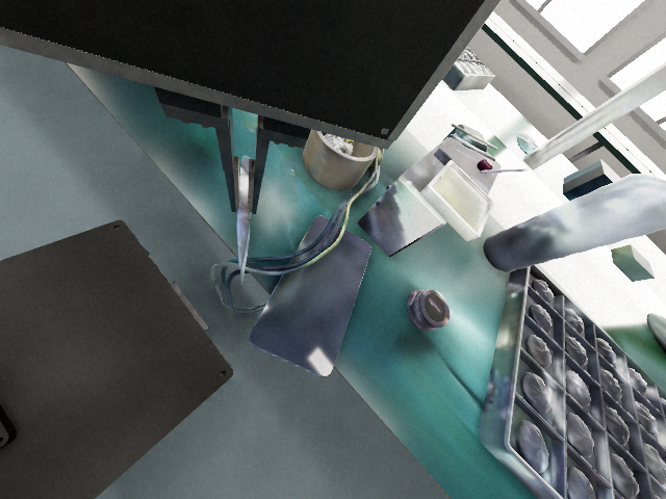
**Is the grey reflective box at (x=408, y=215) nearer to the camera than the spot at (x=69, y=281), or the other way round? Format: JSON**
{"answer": "grey reflective box at (x=408, y=215)"}

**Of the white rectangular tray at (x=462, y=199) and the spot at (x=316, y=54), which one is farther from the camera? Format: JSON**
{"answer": "white rectangular tray at (x=462, y=199)"}

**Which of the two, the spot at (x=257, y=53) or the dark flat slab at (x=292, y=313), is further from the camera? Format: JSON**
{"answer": "dark flat slab at (x=292, y=313)"}

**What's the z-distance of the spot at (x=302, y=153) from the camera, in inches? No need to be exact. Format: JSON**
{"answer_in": 11}

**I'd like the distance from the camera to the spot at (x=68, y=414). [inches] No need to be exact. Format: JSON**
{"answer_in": 15}

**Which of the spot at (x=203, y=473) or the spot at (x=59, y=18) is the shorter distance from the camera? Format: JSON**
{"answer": "spot at (x=59, y=18)"}

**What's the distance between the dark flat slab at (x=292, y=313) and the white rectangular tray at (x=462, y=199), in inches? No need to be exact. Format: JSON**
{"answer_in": 8}

